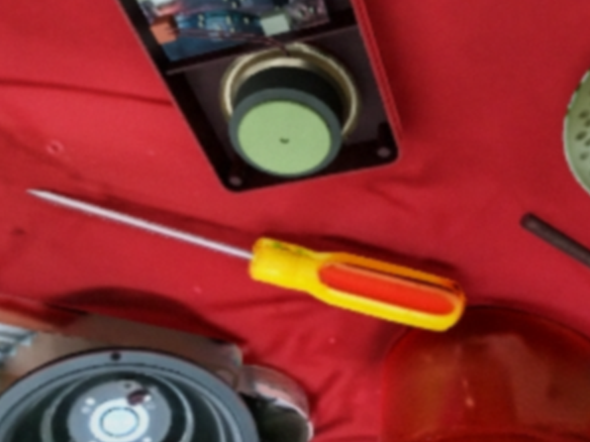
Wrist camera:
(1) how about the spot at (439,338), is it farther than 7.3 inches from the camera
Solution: Yes
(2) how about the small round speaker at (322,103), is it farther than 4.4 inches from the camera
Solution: Yes
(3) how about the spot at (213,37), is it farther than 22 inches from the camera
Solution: No
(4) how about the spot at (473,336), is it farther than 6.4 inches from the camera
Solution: Yes
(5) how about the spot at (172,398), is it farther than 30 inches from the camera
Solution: No
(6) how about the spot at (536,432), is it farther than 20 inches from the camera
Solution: No
